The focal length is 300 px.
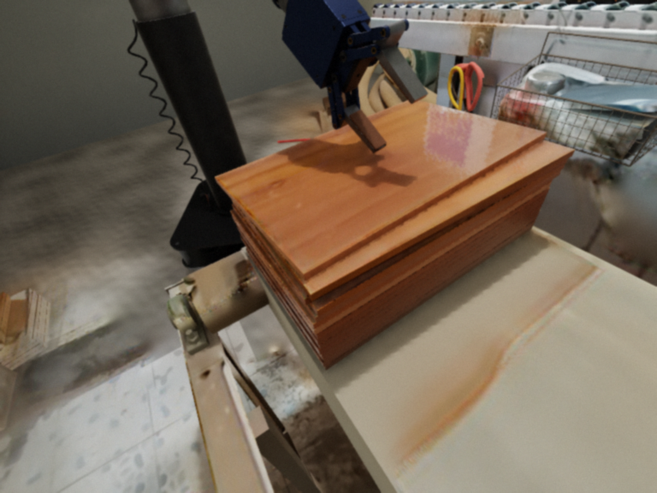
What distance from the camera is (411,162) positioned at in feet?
1.204

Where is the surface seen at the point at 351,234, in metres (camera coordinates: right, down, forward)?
(0.021, -0.011, 0.281)

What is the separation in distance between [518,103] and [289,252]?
0.561m

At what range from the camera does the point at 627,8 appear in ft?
1.598

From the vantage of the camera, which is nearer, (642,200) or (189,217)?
(642,200)

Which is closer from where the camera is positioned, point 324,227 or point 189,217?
point 324,227

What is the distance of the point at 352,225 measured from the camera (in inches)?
11.45

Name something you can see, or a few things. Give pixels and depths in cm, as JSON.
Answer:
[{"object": "brown wood panel", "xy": [292, 193], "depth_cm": 34.7}]

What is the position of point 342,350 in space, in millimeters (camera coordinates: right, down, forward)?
(15, 112, 325)

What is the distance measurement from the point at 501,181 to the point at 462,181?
0.155 ft

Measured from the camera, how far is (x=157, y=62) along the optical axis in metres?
0.811

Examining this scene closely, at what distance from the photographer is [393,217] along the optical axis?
0.959ft

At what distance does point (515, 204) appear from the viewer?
371 millimetres

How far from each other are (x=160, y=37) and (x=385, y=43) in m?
0.760

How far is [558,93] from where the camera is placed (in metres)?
0.544

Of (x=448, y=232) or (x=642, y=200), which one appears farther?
(x=642, y=200)

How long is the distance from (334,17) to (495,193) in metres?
0.241

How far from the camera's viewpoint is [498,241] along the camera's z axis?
405 millimetres
